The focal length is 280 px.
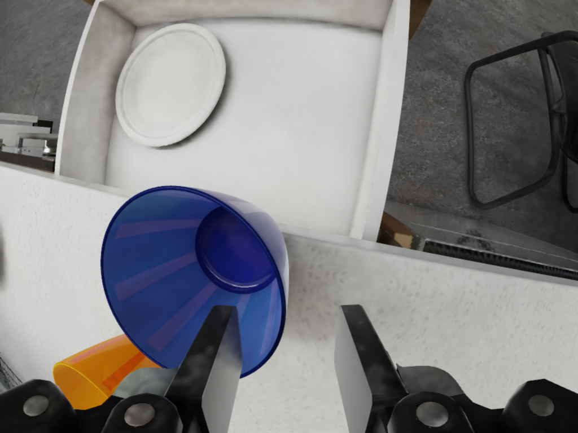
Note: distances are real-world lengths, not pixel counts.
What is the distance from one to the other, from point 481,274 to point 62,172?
1.472ft

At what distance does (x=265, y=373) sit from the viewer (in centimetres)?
18.0

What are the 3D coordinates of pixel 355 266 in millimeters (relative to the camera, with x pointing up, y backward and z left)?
(-30, -159, -39)

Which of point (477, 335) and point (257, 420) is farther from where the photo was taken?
point (257, 420)

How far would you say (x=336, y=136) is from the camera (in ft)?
1.00

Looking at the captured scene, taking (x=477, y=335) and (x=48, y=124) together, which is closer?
(x=477, y=335)

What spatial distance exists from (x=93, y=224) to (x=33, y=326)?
0.23 metres

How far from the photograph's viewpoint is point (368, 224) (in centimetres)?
22.0

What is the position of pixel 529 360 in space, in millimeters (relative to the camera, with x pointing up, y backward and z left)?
(-122, -147, -204)

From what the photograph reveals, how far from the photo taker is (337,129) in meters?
0.30

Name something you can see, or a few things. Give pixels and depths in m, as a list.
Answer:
- plate (169, 81): 0.321 m
- chair (545, 43): 0.379 m

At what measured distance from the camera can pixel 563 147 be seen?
17.42 inches

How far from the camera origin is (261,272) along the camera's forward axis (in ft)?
0.52

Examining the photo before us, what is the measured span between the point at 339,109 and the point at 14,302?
512 millimetres

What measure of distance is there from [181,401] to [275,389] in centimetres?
17.7

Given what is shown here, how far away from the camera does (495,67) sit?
2.724ft

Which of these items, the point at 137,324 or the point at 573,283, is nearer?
the point at 137,324

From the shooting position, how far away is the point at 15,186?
0.667ft
